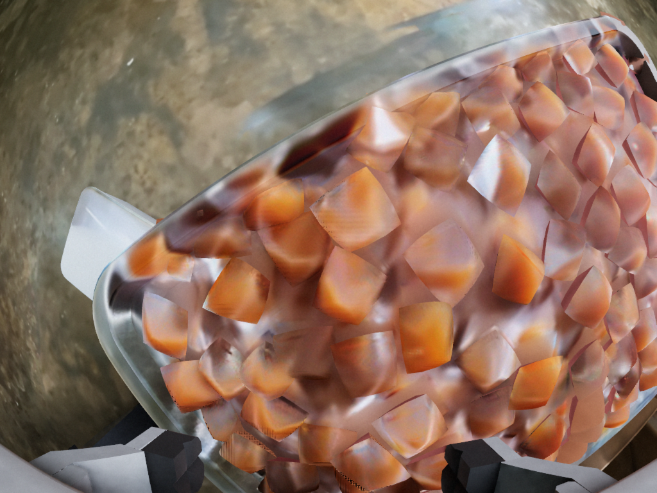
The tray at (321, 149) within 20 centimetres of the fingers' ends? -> Yes.
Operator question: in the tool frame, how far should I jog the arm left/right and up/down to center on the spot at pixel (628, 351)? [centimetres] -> Right 14.4 centimetres / up 1.5 centimetres.
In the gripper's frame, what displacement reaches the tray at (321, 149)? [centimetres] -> Left 0.1 centimetres / up 10.2 centimetres / forward 2.7 centimetres.
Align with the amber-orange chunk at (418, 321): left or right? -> Right.
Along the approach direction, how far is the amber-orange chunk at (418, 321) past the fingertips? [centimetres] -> 2.5 centimetres.
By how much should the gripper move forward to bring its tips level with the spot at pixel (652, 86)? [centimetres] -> 1.7 centimetres.
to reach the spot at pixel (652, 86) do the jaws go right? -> Yes.
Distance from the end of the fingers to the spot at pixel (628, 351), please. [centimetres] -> 14.7 centimetres.
